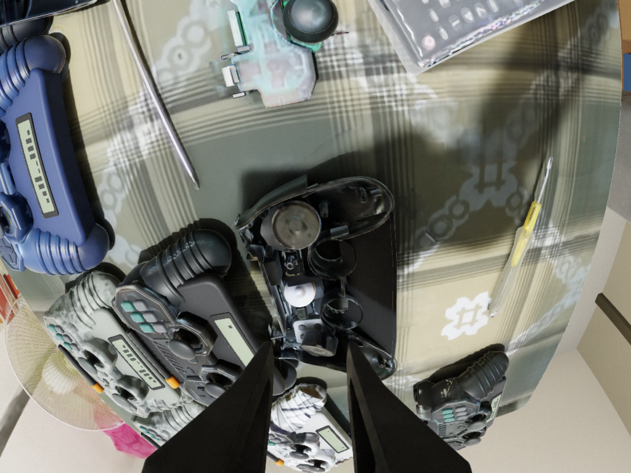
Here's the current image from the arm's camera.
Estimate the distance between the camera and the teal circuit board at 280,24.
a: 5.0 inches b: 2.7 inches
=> a
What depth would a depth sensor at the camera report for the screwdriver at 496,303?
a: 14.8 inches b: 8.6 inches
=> b
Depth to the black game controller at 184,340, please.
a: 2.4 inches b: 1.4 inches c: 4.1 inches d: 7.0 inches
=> d
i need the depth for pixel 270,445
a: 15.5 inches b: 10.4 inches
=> b
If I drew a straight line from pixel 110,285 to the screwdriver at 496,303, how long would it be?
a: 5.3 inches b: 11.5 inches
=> b
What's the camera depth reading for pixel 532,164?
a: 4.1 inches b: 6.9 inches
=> b
